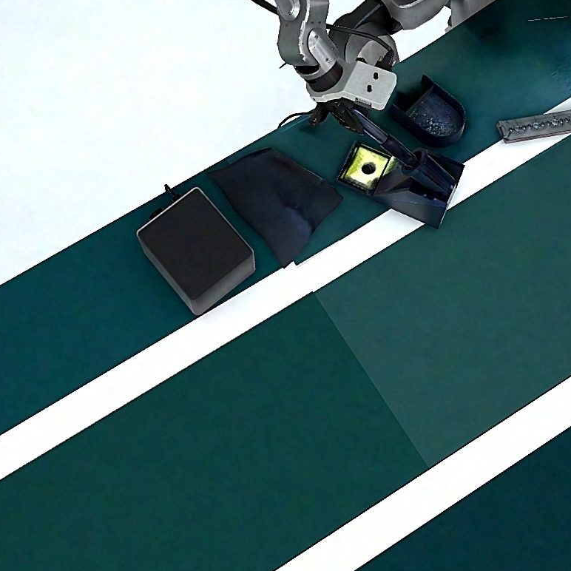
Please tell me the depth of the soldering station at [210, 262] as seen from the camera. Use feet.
3.9
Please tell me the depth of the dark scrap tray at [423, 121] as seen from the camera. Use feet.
4.4
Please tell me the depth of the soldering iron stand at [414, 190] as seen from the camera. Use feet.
4.0
